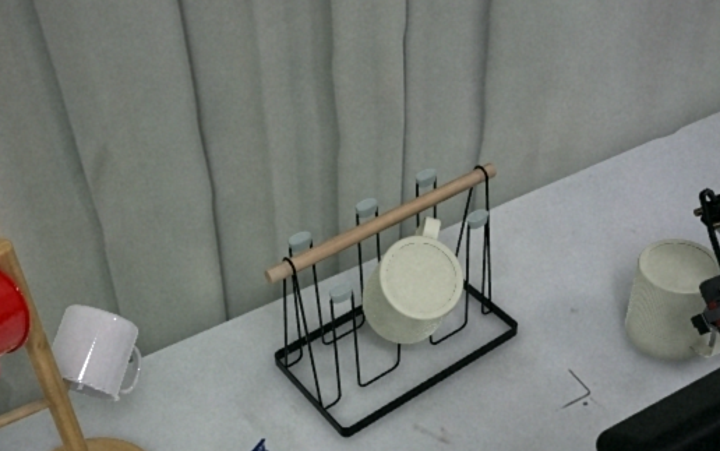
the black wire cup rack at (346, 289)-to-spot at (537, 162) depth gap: 331 millimetres.
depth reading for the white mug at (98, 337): 875 millimetres.
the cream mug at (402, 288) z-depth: 945 millimetres.
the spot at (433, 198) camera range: 982 millimetres.
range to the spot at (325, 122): 1050 millimetres.
